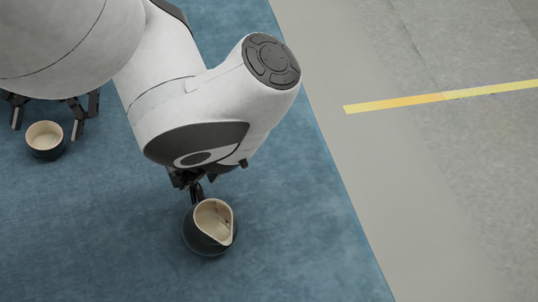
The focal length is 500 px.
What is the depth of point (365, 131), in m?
1.957
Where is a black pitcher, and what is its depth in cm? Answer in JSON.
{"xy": [212, 223], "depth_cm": 83.6}
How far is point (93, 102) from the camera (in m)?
0.818
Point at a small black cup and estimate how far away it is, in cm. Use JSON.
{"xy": [51, 143], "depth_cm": 84.6}
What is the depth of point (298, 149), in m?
0.952
